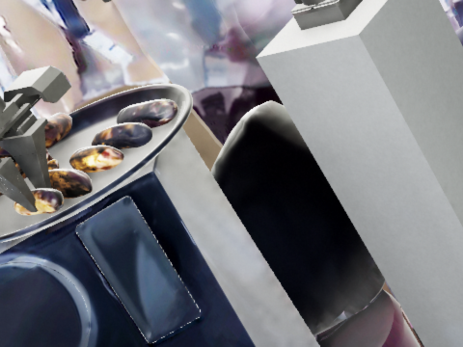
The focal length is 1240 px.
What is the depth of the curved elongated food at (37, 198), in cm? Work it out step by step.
Actual size ≈ 2.4 cm
Edges: (37, 189), (38, 213)
Size in the image = √((38 - 37)² + (213 - 189)²) = 24 px
Distance from the camera = focal length × actual size / size in the image = 1240 × 2.4 / 24 = 124.0 cm
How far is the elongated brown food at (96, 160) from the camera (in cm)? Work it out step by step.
Actual size ≈ 2.7 cm
Edges: (96, 145), (96, 172)
Size in the image = 172 - 145 = 27 px
Distance from the camera = focal length × actual size / size in the image = 1240 × 2.7 / 27 = 124.0 cm
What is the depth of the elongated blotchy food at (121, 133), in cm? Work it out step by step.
Actual size ≈ 2.6 cm
Edges: (120, 124), (123, 149)
Size in the image = √((123 - 120)² + (149 - 124)²) = 25 px
Distance from the camera = focal length × actual size / size in the image = 1240 × 2.6 / 25 = 129.0 cm
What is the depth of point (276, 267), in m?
1.595
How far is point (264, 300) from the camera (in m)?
1.389
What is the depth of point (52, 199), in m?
1.185
